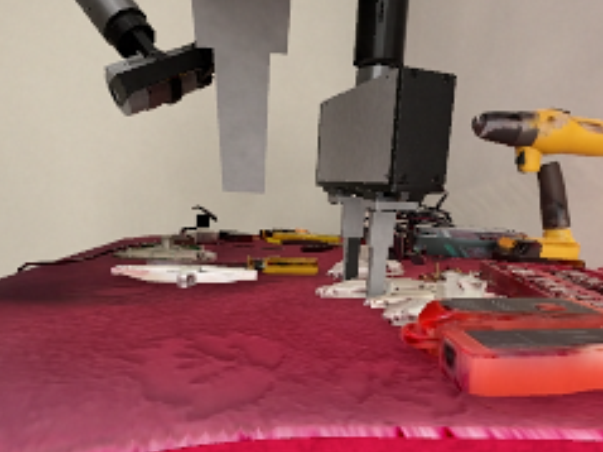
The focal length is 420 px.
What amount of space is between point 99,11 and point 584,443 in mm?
682

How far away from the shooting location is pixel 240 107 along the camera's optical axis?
0.114 m

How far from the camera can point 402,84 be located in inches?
11.35

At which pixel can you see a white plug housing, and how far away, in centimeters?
(195,273), 37.4 centimeters

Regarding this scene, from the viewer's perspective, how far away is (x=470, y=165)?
1219 millimetres

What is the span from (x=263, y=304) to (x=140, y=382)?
14.8 cm

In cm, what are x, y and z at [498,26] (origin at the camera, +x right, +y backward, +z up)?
(50.8, -111.8, 50.4)

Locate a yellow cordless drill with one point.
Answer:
(546, 135)

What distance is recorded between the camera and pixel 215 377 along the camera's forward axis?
7.83 inches

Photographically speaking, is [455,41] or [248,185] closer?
[248,185]

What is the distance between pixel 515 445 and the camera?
16.5 cm

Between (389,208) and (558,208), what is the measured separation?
33.3 centimetres

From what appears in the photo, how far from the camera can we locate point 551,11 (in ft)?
2.924

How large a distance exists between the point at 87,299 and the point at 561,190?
546 mm

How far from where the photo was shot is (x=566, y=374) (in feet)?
0.646

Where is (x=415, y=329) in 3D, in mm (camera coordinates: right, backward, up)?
(71, -257, -66)

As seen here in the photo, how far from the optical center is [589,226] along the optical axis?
723 millimetres
